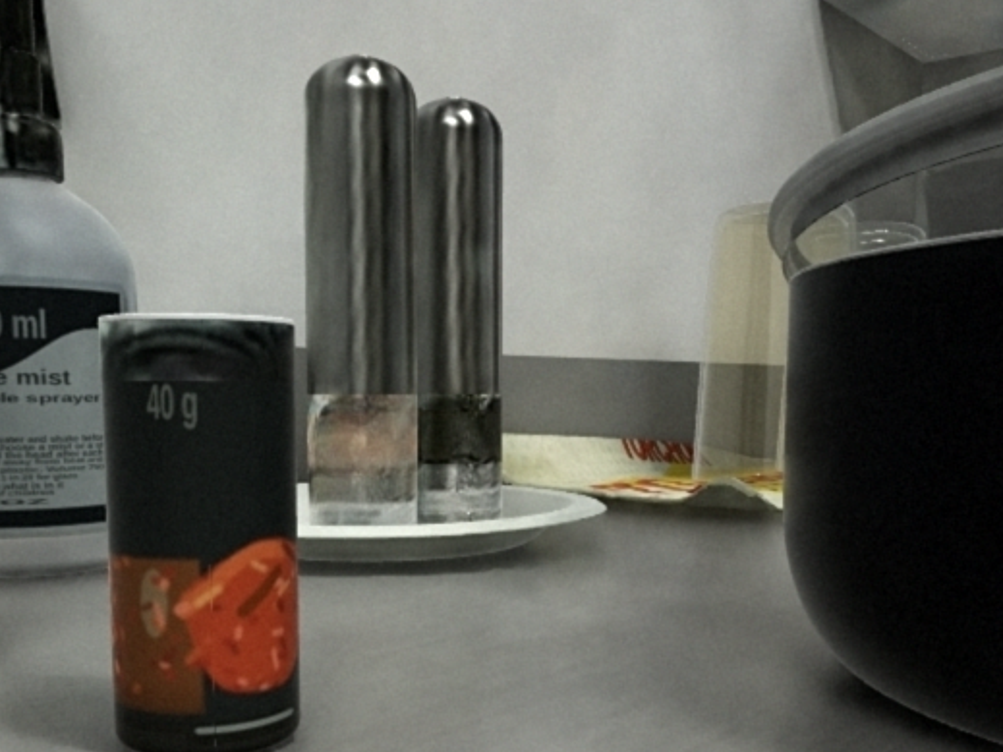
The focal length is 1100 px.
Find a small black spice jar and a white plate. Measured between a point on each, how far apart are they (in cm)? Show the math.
Small black spice jar: at (227, 575), depth ≈ 22.1 cm
White plate: at (399, 542), depth ≈ 46.7 cm
Gap in the image plane ≈ 1.9 cm
Depth gap = 46.7 - 22.1 = 24.6 cm
Straight-line distance = √(gap in the image plane² + depth gap²) = √(1.9² + 24.6²) = 24.7 cm
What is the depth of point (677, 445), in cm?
99.2
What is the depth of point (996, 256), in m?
0.206
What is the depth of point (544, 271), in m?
0.859
